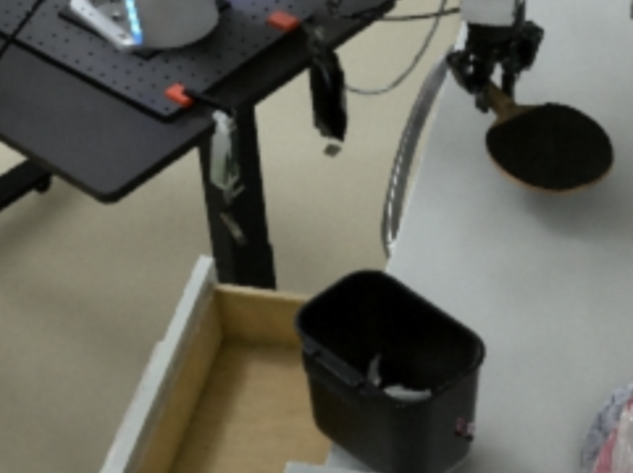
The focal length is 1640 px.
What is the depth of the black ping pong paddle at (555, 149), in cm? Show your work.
Actual size ≈ 16.5 cm
Opposite edges: (488, 128), (611, 167)
Size in pixels = √((611 - 488)² + (167 - 128)²) = 129 px
Depth = focal length × actual size / size in pixels = 1640 × 16.5 / 129 = 209.8 cm
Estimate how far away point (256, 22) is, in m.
2.349
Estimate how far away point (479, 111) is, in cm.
223.3
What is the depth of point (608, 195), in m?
2.091
